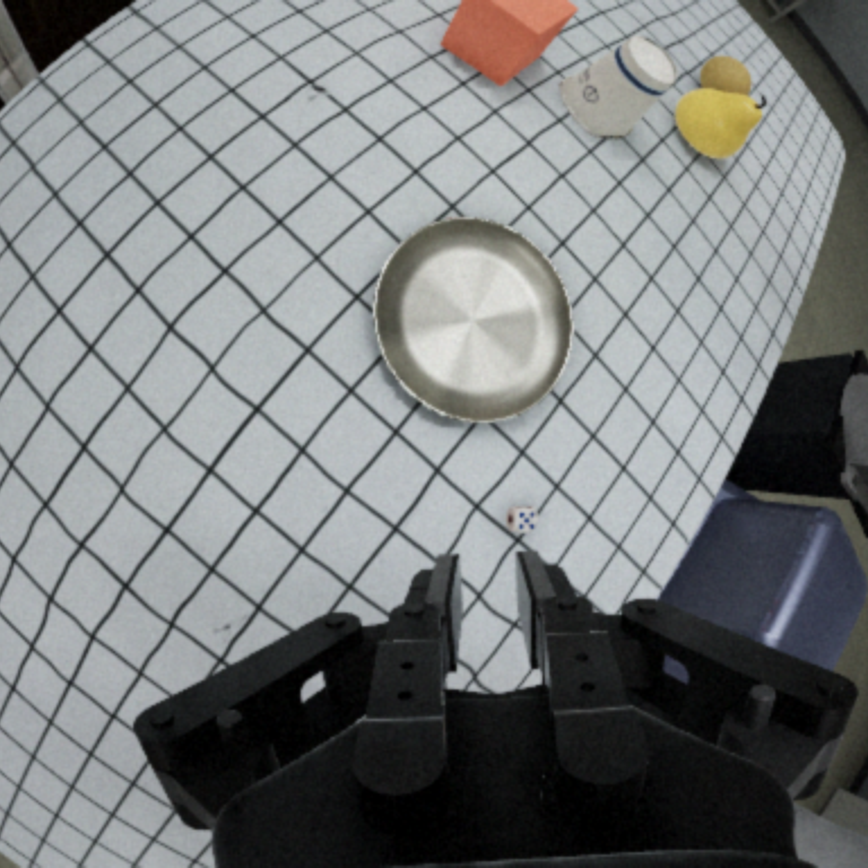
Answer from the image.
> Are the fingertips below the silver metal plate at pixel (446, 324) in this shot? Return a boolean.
True.
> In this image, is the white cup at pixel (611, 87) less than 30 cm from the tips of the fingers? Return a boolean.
false
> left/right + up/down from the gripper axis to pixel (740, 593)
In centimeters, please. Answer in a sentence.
The gripper should go 28.5 cm right and 16.8 cm down.
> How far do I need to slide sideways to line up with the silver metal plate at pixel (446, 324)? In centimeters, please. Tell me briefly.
Looks like 2.3 cm left.
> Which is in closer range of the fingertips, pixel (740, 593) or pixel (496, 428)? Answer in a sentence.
I'd say pixel (496, 428).
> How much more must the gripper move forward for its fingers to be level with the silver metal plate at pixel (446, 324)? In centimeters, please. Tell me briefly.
Something like 17.4 cm.
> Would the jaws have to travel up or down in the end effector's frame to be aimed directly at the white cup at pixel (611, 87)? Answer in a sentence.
It's up.
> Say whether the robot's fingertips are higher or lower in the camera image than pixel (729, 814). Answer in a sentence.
The robot's fingertips are higher in the camera image.
